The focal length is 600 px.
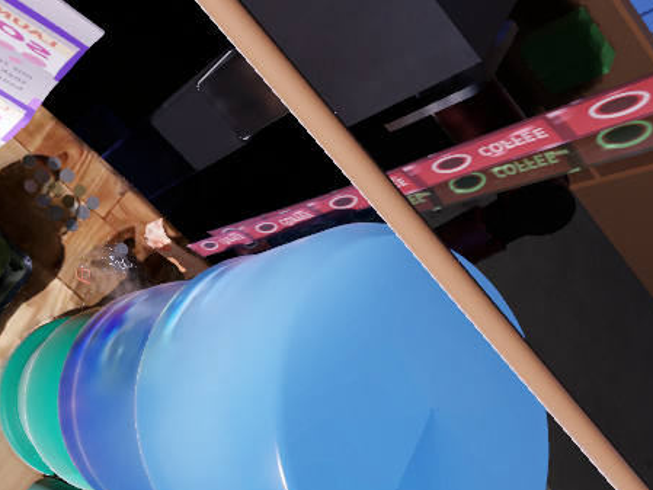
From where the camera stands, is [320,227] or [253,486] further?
[320,227]

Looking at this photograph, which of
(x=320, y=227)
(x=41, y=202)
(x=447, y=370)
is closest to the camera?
(x=447, y=370)

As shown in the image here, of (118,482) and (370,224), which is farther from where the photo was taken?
(118,482)

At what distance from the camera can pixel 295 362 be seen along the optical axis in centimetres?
35.2

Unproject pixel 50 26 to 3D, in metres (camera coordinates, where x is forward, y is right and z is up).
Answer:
(0.332, -0.166, 0.132)

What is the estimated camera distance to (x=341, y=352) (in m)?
0.37

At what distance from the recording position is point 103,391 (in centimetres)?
54.0

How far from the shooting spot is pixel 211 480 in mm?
379

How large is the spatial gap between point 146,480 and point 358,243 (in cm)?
28.4

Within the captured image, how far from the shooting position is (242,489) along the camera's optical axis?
35.2 centimetres

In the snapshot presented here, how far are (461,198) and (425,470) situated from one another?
0.17m

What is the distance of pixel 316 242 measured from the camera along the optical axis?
15.98 inches

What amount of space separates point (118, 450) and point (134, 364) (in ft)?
0.27

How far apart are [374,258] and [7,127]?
31.0cm

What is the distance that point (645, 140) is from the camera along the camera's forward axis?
1.142ft

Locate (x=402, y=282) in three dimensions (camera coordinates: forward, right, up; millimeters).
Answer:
(419, 46, -24)

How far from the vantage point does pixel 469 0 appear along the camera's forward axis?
2.888ft
